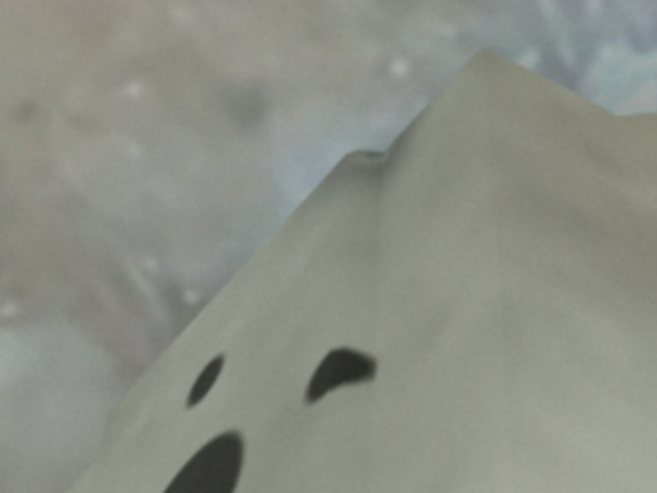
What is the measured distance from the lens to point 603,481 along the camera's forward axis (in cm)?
13.5

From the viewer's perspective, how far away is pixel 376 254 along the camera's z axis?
18.1 cm

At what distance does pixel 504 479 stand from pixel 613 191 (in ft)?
0.18

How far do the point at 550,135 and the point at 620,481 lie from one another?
0.176 ft

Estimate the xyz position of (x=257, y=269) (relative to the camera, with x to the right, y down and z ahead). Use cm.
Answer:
(-0.8, 0.3, 20.2)

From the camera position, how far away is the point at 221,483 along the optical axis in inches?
6.74

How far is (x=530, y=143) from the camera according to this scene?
177 millimetres

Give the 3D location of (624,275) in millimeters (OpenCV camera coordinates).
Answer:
(27, 3, 165)

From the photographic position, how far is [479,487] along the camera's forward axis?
133mm

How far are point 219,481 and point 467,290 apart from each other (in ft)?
0.11

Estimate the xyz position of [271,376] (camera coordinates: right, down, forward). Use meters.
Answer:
(-0.006, 0.013, 0.177)

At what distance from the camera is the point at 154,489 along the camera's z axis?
0.19 metres

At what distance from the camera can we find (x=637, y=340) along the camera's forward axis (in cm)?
15.6

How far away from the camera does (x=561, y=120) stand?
0.610 feet

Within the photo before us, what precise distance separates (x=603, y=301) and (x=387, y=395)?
2.1cm

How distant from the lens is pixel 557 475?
0.13m
